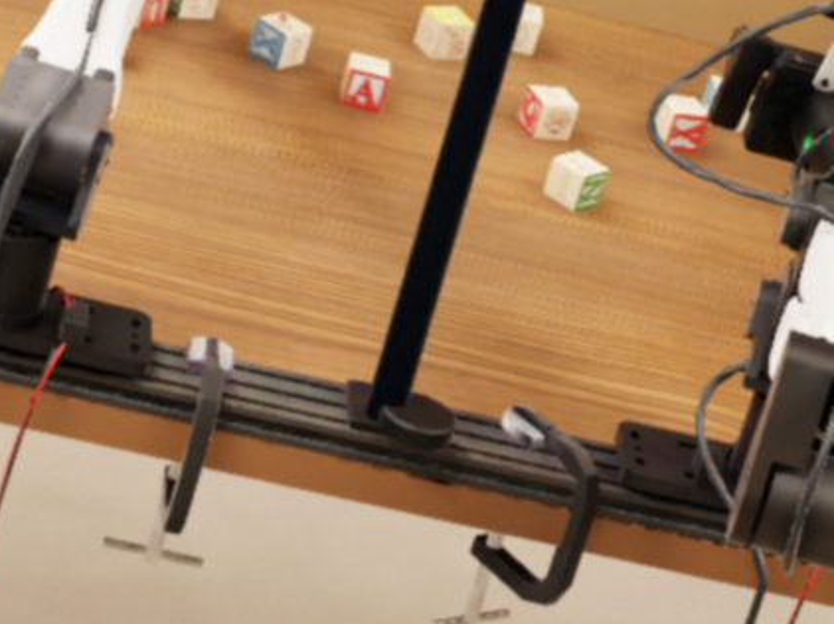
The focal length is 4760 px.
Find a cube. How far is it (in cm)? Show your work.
Location: (360, 89)
Edge pixels: (359, 108), (371, 57)
Size in pixels = √((371 - 359)² + (108 - 57)²) = 52 px
Physical size ≈ 3.8 cm
Distance from the camera = focal length · physical size / size in pixels = 4760 · 3.8 / 52 = 347.8 cm
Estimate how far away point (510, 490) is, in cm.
293.7
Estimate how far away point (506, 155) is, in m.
3.40
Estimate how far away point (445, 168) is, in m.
2.85
